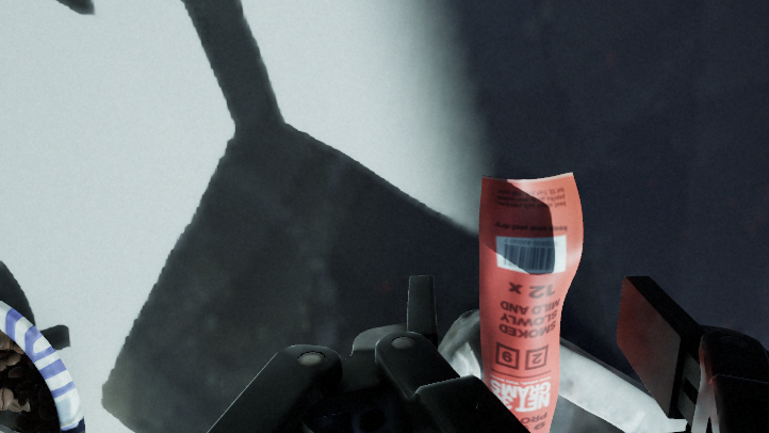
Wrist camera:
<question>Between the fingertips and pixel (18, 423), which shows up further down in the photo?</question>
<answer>pixel (18, 423)</answer>
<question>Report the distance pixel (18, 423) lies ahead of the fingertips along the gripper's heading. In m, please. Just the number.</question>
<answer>0.102</answer>
